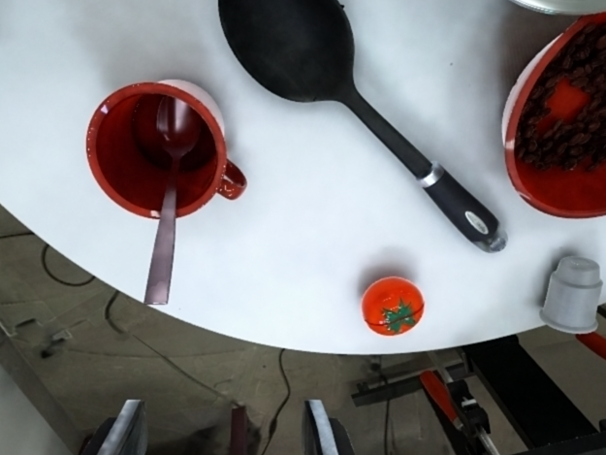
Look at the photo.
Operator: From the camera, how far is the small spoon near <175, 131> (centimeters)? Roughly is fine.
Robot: 28
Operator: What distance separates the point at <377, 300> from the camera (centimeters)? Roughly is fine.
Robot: 37
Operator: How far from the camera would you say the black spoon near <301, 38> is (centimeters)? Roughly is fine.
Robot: 29
